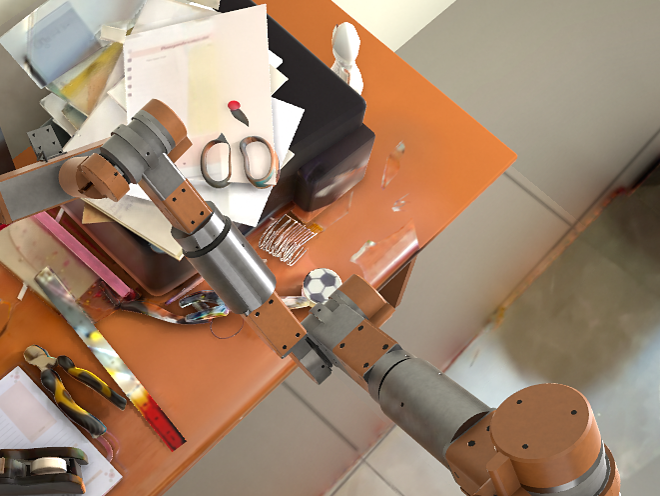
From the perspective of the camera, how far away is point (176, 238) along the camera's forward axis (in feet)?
3.13

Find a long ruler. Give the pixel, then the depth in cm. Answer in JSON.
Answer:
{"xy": [166, 424], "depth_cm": 136.3}

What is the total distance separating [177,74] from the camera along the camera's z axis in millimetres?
1313

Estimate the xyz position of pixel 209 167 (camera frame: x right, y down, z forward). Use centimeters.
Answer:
(-15.2, -10.1, 125.9)

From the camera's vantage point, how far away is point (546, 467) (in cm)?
69.0

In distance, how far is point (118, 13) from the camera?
4.434 ft

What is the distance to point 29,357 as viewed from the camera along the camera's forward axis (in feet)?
4.51

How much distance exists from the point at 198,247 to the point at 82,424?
1.637ft

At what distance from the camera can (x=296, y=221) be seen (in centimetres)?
148.5

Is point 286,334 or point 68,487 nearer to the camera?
point 286,334

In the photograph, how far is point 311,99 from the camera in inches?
54.74

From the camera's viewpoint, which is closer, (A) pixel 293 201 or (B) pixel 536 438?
(B) pixel 536 438

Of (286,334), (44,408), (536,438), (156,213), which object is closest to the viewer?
(536,438)

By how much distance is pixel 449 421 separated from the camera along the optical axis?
878 mm

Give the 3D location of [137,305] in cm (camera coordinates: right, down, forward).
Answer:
(-27.3, 8.1, 142.2)

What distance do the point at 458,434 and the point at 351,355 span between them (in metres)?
0.17

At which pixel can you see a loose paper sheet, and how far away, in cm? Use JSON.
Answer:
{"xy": [169, 67], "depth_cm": 131.7}

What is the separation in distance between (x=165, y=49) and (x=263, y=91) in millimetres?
147

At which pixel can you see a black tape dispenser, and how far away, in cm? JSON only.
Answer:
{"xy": [50, 473], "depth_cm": 127.9}

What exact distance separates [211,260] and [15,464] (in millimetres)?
498
